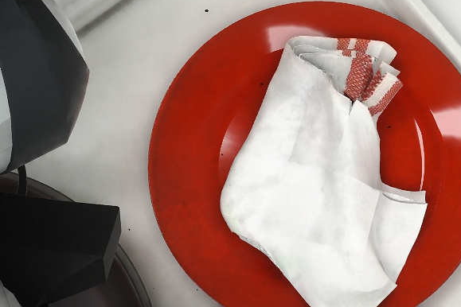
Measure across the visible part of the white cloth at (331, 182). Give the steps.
Real size: about 19.2 cm
Edges: (290, 282), (389, 44)
Size in pixels = sqrt((389 - 290)^2 + (282 - 44)^2) = 258 px
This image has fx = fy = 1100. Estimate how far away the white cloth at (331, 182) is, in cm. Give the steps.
Depth = focal length * real size / size in pixels = 1100 * 19.2 / 258 = 81.9 cm
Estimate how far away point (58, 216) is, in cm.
55.9
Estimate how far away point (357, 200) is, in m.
0.800
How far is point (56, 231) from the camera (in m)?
0.553
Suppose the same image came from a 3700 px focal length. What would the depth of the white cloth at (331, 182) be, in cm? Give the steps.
Depth = focal length * real size / size in pixels = 3700 * 19.2 / 258 = 275.3 cm
